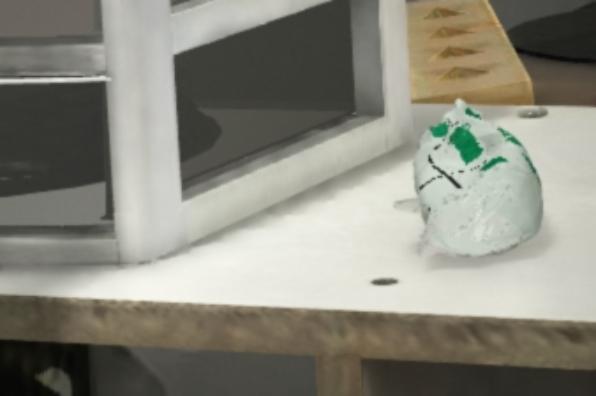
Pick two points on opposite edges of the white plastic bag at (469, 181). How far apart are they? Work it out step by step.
True size ≈ 3.8 cm
Opposite edges: (409, 212), (527, 152)
Size in the image = √((527 - 409)² + (212 - 152)²) = 132 px
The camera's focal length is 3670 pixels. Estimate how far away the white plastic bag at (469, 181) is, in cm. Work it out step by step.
Distance = focal length × true size / size in the image = 3670 × 3.8 / 132 = 105.7 cm
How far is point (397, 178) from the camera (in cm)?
111.7
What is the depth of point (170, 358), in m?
2.248
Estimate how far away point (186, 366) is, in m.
2.244
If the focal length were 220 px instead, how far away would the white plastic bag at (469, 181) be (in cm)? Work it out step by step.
Distance = focal length × true size / size in the image = 220 × 3.8 / 132 = 6.3 cm
